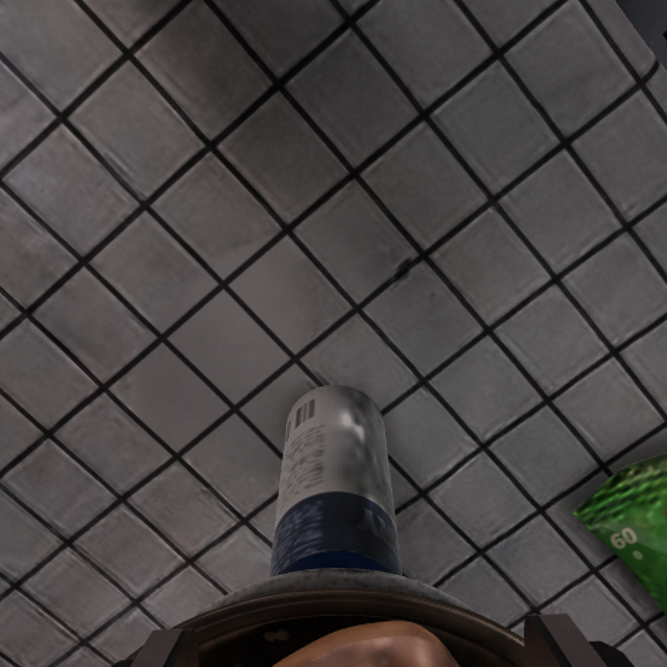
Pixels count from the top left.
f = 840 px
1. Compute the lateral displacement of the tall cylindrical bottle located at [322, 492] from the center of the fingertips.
11 mm left.
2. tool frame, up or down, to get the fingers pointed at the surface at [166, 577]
Down.
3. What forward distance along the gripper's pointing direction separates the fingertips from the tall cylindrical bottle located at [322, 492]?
159 mm.
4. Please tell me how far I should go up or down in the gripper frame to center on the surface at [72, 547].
55 mm down.
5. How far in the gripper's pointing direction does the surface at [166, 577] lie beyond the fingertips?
280 mm.
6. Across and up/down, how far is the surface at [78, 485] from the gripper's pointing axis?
132 mm left, 22 mm down.
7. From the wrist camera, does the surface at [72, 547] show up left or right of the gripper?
Left.
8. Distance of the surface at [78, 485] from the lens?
405 mm.
